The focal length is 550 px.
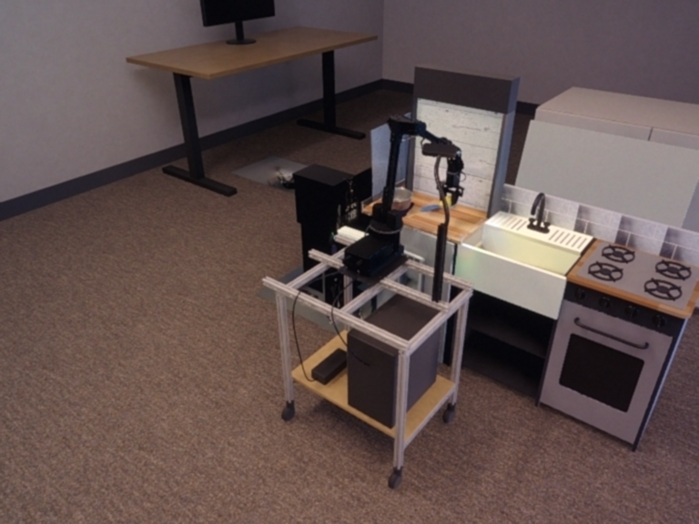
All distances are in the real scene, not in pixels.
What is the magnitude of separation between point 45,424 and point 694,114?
2650mm

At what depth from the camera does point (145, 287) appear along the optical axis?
2.471m

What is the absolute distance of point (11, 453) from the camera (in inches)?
66.60

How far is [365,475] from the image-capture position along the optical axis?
1613mm

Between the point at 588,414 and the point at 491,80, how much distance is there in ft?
3.526

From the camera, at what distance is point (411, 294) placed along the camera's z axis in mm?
1505

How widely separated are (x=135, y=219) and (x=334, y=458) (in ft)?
6.484

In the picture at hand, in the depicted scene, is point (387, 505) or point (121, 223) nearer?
point (387, 505)

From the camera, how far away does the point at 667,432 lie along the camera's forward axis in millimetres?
1740

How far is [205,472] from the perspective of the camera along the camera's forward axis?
5.335 feet

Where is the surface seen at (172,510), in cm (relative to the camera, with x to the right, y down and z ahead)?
(-48.6, 68.3, 152.0)

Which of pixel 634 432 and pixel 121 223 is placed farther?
pixel 121 223

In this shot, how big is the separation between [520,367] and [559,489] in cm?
47.6

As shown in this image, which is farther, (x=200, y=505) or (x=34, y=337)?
(x=34, y=337)

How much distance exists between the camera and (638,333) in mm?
1509

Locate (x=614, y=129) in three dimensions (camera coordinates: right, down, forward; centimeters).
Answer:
(103.1, -51.5, 215.2)

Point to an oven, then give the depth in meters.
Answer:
(624,373), 1.588 meters

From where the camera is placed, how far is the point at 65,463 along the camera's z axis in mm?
1658
